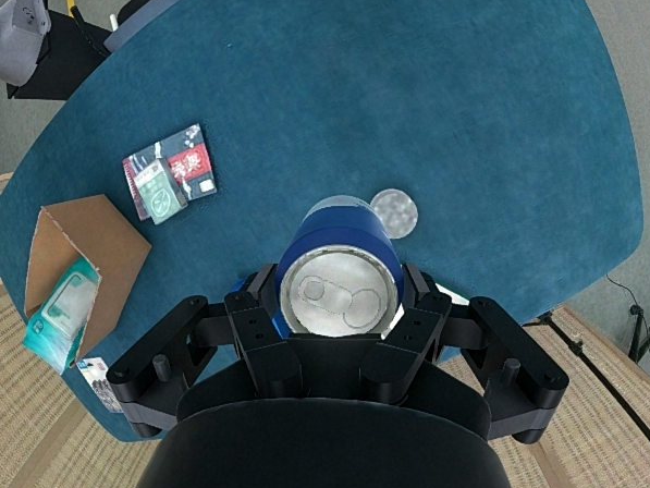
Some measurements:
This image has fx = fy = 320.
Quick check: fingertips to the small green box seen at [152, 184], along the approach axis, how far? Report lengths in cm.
21.8 cm

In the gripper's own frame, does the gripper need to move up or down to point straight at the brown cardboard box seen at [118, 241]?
down

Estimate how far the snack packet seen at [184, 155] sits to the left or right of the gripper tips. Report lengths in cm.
21.6 cm left

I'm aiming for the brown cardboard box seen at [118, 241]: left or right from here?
left

